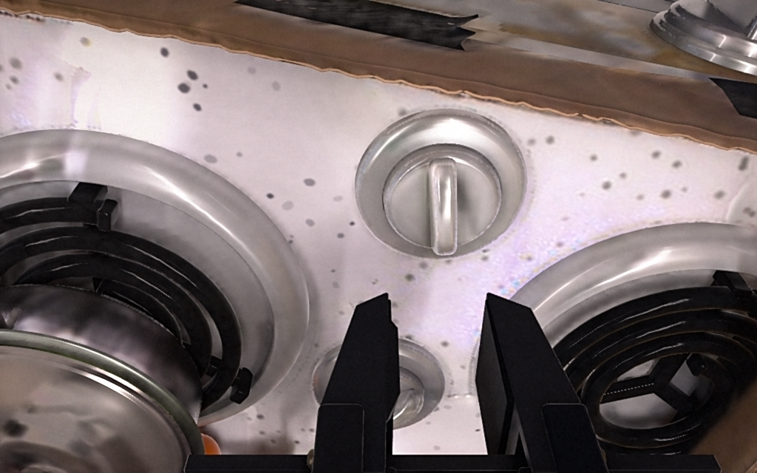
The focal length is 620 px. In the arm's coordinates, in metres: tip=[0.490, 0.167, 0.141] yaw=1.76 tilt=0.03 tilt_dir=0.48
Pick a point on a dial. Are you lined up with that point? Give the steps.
Dial: pixel (435, 195)
Where the gripper would land: (422, 226)
Gap right in the image: about 0.002 m
Gap up in the image: about 0.016 m
Image right, in the arm's axes = (cos(yaw), sin(yaw)) = (cos(1.76), sin(1.76)) = (-0.188, 0.982)
Image up, in the arm's axes = (-sin(yaw), cos(yaw)) = (-0.982, -0.188)
Move = gap right * image right + gap up * image up = 0.002 * (-0.188, 0.982) + 0.016 * (-0.982, -0.188) = (-0.016, -0.001) m
New position = tip + move = (0.490, 0.167) + (-0.016, -0.001) = (0.474, 0.166) m
Distance to move = sqrt((-0.016)^2 + (-0.001)^2) = 0.016 m
Lined up (within 0.02 m)? 0.016 < 0.02, so yes
